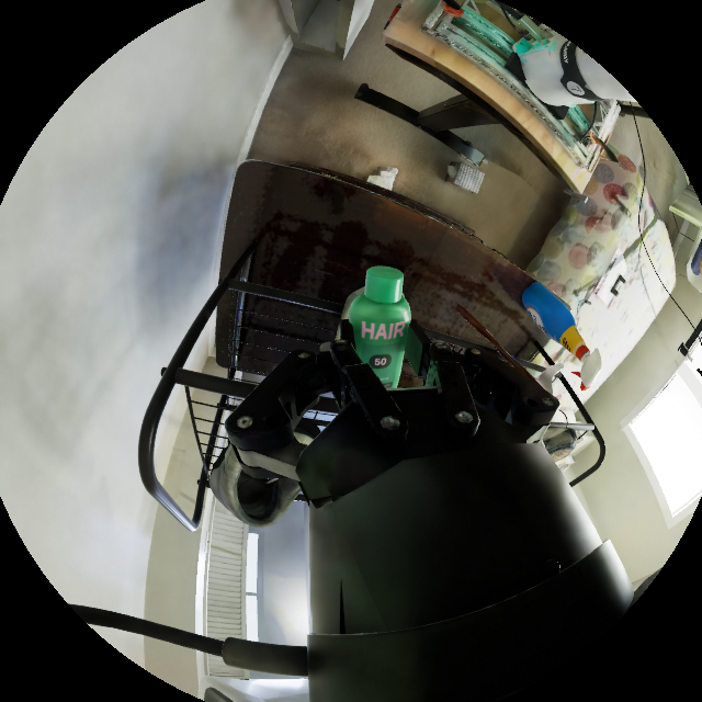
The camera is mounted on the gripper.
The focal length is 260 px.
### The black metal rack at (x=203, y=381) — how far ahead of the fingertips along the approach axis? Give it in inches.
0.4 in.

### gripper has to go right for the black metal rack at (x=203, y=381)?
no

